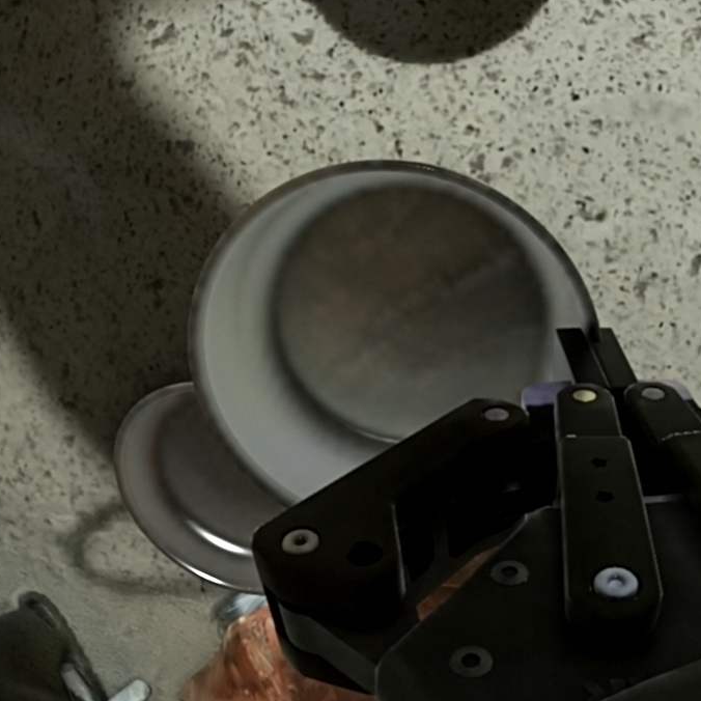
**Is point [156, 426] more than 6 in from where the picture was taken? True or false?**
true

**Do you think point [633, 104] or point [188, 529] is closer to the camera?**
Point [633, 104] is nearer the lens.

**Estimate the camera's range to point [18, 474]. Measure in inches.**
Estimated at 15.5 in.

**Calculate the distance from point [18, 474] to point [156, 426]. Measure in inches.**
They're about 5.2 in apart.

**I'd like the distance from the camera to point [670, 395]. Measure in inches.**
Its depth is about 4.7 in.

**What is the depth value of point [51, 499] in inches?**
15.5 in, roughly.

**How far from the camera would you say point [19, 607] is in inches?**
That's 18.3 in.

